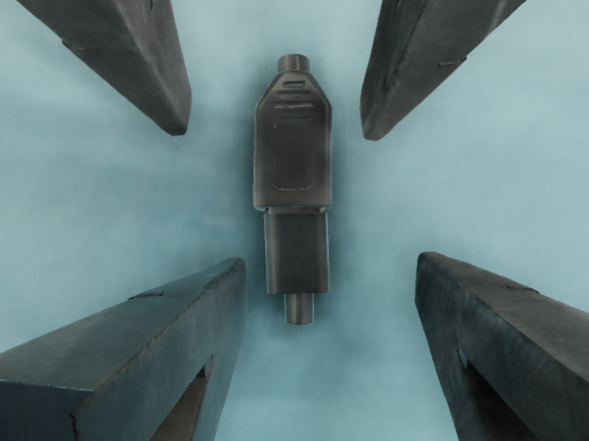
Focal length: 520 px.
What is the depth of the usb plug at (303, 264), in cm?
11.7
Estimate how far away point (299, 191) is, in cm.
11.5
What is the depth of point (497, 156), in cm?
12.7
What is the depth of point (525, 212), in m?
0.126
